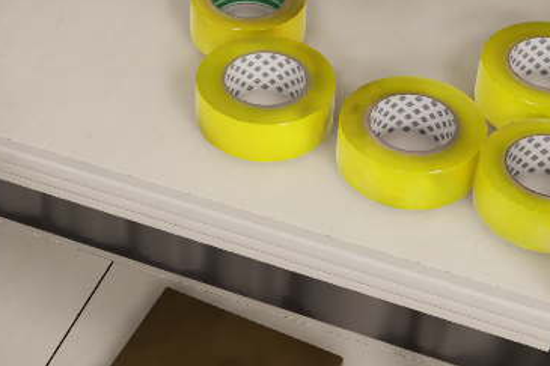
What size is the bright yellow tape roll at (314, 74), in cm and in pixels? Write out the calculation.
True size ≈ 12.9 cm
Opposite edges: (196, 99), (334, 99)
Size in pixels = 334 - 196 = 138 px
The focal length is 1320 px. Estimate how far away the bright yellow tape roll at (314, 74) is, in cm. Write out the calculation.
Distance from the camera = focal length * true size / size in pixels = 1320 * 12.9 / 138 = 123.4 cm
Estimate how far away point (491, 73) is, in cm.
124.2
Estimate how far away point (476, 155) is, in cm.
116.4
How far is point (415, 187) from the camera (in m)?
1.158
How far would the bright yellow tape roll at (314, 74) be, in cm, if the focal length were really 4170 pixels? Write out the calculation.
Distance from the camera = focal length * true size / size in pixels = 4170 * 12.9 / 138 = 389.8 cm
